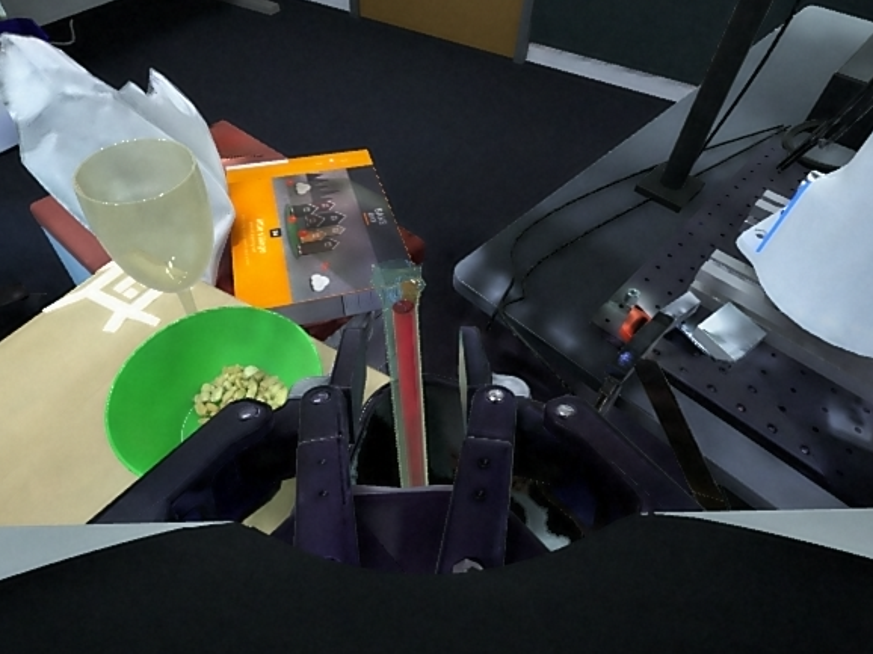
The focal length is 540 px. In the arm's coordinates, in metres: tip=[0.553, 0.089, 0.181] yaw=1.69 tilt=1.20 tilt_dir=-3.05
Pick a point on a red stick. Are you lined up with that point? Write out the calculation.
Red stick: at (402, 355)
Where the gripper would land if it went straight down: (398, 573)
Offset right in the image ≈ -0.003 m
Offset up in the image ≈ 0.051 m
Image right, in the arm's axes = (cos(yaw), sin(yaw)) = (cos(1.69), sin(1.69)) = (-0.119, 0.993)
Image up, in the arm's axes = (-sin(yaw), cos(yaw)) = (-0.993, -0.119)
Move = offset right · image right + offset up · image up = -0.003 · (-0.119, 0.993) + 0.051 · (-0.993, -0.119) = (-0.050, -0.009) m
Target = tip + move = (0.553, 0.089) + (-0.050, -0.009) = (0.503, 0.080) m
Length of the move = √((-0.050)² + (-0.009)²) = 0.051 m
Lined up (within 0.02 m)? 0.051 ≥ 0.02, so no
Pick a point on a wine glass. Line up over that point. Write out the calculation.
Wine glass: at (144, 203)
Where the gripper would land if it went straight down: (398, 573)
Offset right in the image ≈ -0.172 m
Offset up in the image ≈ 0.159 m
Image right, in the arm's axes = (cos(yaw), sin(yaw)) = (cos(1.69), sin(1.69)) = (-0.119, 0.993)
Image up, in the arm's axes = (-sin(yaw), cos(yaw)) = (-0.993, -0.119)
Move = offset right · image right + offset up · image up = -0.172 · (-0.119, 0.993) + 0.159 · (-0.993, -0.119) = (-0.137, -0.190) m
Target = tip + move = (0.553, 0.089) + (-0.137, -0.190) = (0.416, -0.101) m
Length of the move = √((-0.137)² + (-0.190)²) = 0.234 m
Lined up already (within 0.02 m)? 0.234 ≥ 0.02, so no
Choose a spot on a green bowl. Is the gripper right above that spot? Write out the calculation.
Green bowl: at (147, 394)
Where the gripper would land if it went straight down: (398, 573)
Offset right in the image ≈ -0.206 m
Offset up in the image ≈ 0.118 m
Image right, in the arm's axes = (cos(yaw), sin(yaw)) = (cos(1.69), sin(1.69)) = (-0.119, 0.993)
Image up, in the arm's axes = (-sin(yaw), cos(yaw)) = (-0.993, -0.119)
Move = offset right · image right + offset up · image up = -0.206 · (-0.119, 0.993) + 0.118 · (-0.993, -0.119) = (-0.093, -0.219) m
Target = tip + move = (0.553, 0.089) + (-0.093, -0.219) = (0.460, -0.130) m
Length of the move = √((-0.093)² + (-0.219)²) = 0.238 m
Lined up (within 0.02 m)? 0.238 ≥ 0.02, so no
